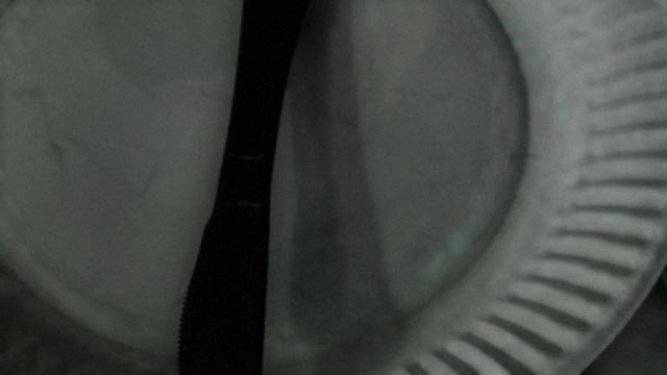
- Find the distance between the black knife at (205,342) and the camera.
[a] 42 centimeters
[b] 65 centimeters
- [a]
- Camera distance of the point at (46,253)?
[a] 93 centimeters
[b] 45 centimeters
- [b]
- In this picture, how far from the camera is the point at (372,302)?
[a] 44 centimeters
[b] 66 centimeters
- [a]
- What's the depth to the point at (604,110)?
[a] 46 centimeters
[b] 70 centimeters
- [a]
- Measure the straight-line distance from the black knife at (205,342) to the point at (302,14).
[a] 7 centimeters
[b] 15 centimeters
[c] 10 centimeters
[d] 21 centimeters
- [c]
- Estimate the camera's range to the point at (443,263).
[a] 45 centimeters
[b] 78 centimeters
- [a]
- Between the point at (547,266) and the point at (46,253), how far is it?
[a] 20 centimeters
[b] 12 centimeters
[c] 7 centimeters
- [b]
